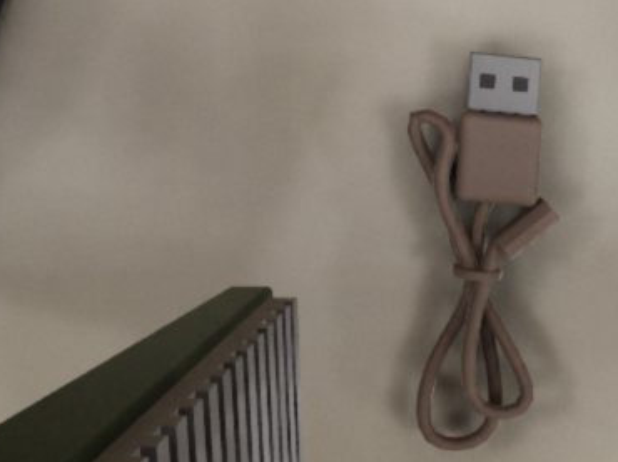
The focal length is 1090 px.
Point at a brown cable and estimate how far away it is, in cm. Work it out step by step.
Position in the image: (498, 100)
Edges: (480, 51), (491, 435)
Size in the image = sqrt((491 - 480)^2 + (435 - 51)^2) = 384 px
Real size: about 6.6 cm
Distance = focal length * real size / size in the image = 1090 * 6.6 / 384 = 18.7 cm
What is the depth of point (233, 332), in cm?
10.0
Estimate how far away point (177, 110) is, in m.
0.189
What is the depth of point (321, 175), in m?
0.191
